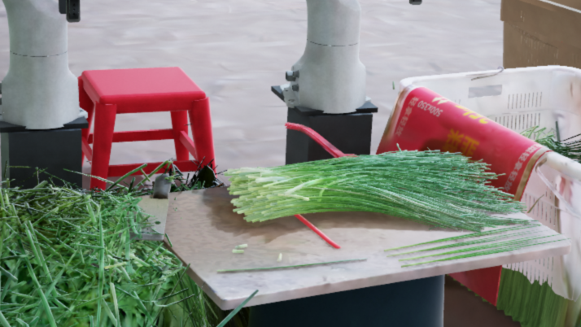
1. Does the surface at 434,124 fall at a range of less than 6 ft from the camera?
no
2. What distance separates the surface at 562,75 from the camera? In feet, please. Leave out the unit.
9.6
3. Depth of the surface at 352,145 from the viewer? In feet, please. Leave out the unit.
8.9
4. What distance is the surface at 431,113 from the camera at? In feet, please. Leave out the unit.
8.4
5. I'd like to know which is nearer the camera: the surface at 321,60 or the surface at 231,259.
surface at 231,259
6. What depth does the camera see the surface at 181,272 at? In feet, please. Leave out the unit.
6.6
